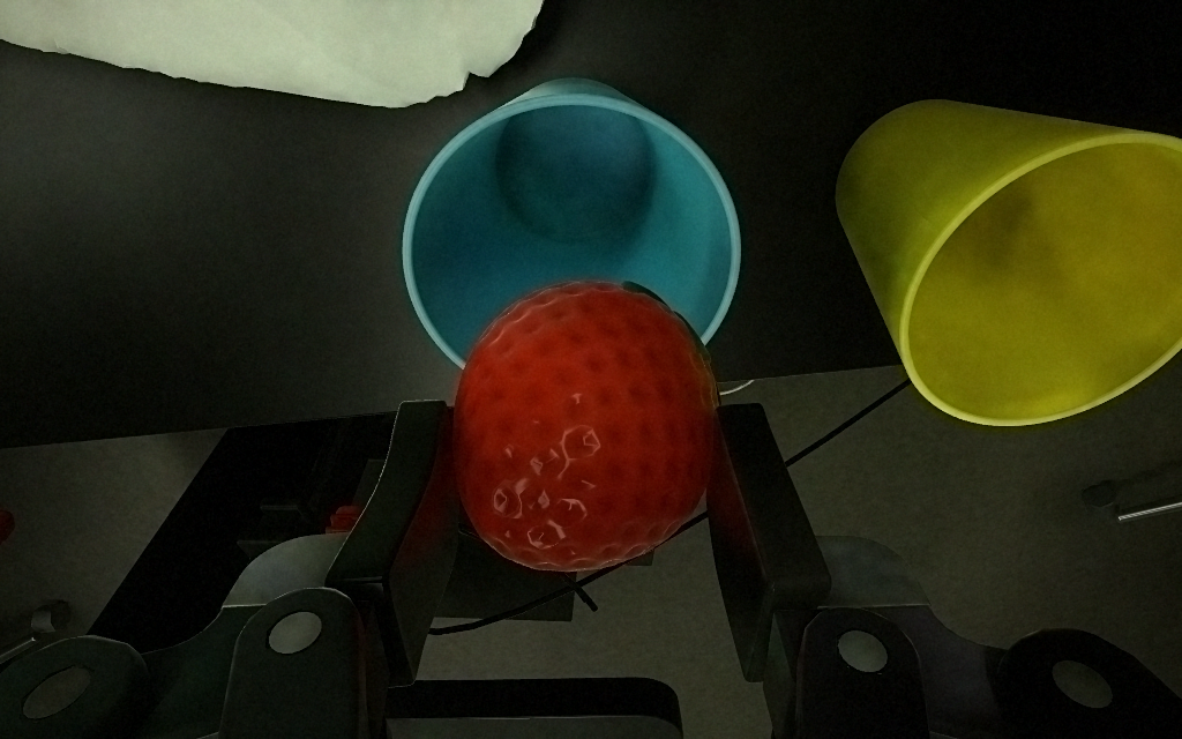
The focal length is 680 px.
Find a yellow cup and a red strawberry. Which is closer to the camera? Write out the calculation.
Yellow cup: at (1046, 278), depth ≈ 21.1 cm
Red strawberry: at (575, 446), depth ≈ 9.5 cm
Comparison: 9.5 < 21.1
Closer to the camera: red strawberry
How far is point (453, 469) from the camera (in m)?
0.11
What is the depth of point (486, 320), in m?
0.19
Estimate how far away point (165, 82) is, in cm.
21.7
